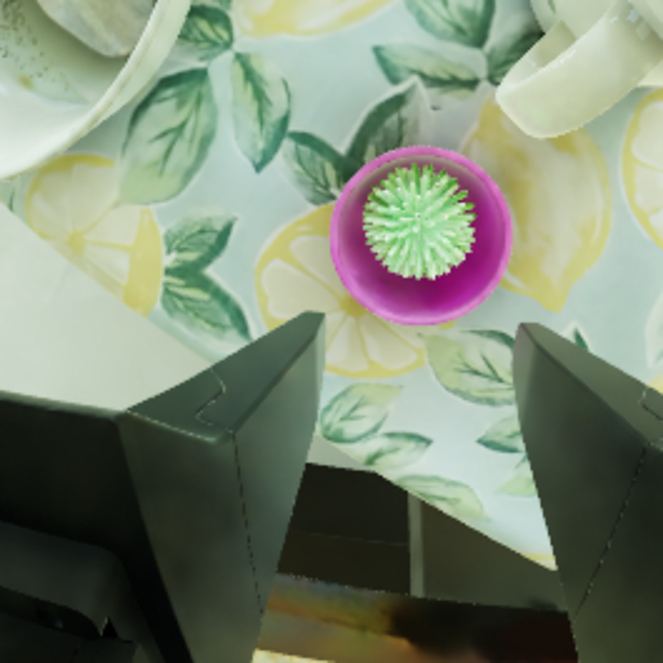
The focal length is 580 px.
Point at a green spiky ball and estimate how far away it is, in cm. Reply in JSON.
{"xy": [414, 238], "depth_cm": 18.2}
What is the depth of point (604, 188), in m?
0.214
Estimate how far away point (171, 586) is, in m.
0.044
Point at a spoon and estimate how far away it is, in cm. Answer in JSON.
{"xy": [118, 3], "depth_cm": 18.0}
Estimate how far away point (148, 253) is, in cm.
21.7
